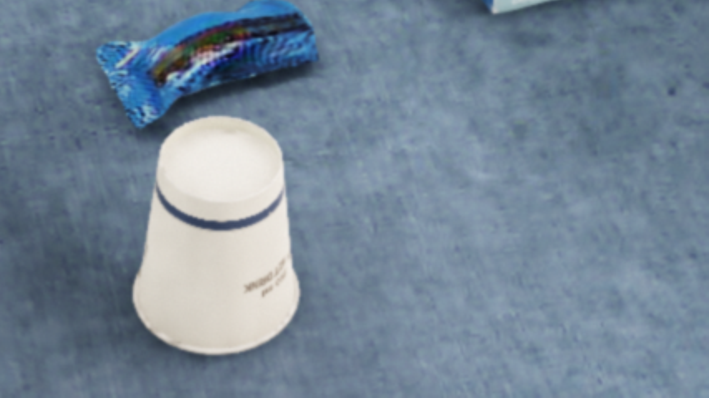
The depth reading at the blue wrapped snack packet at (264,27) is 97.9cm.
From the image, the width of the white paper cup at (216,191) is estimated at 6.4cm.
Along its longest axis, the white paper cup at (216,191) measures 10.4cm.
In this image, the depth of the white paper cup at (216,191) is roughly 80.2cm.
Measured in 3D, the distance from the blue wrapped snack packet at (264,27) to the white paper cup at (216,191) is 19.4cm.
